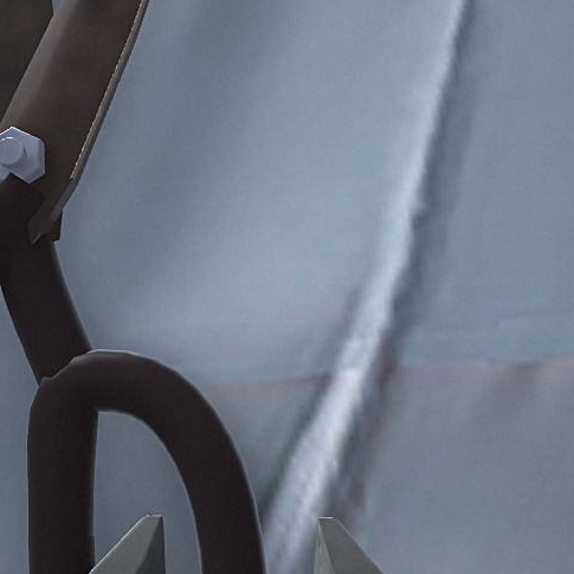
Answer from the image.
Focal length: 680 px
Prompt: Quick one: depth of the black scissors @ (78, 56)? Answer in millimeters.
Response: 144

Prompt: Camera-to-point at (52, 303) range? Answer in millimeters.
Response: 132

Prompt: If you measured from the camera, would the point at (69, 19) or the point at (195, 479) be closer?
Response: point at (195, 479)

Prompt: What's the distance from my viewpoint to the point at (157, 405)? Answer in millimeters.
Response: 126

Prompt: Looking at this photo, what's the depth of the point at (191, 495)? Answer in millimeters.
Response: 125

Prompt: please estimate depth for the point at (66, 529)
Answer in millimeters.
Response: 121

